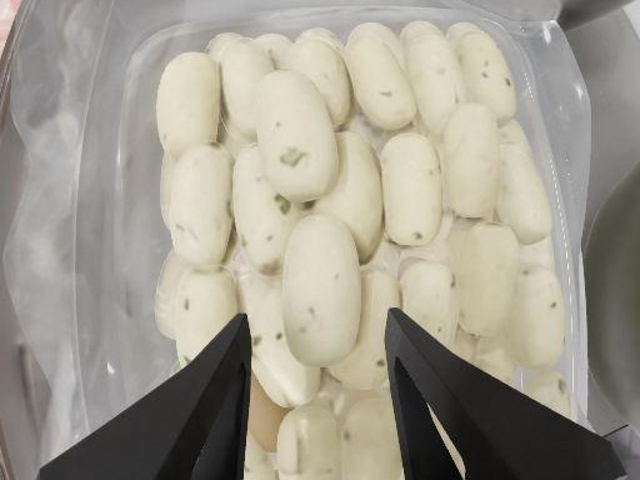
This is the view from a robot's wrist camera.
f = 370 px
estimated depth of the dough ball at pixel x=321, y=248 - 13.2 cm.
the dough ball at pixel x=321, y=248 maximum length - 5.6 cm.
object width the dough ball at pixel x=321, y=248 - 2.9 cm.
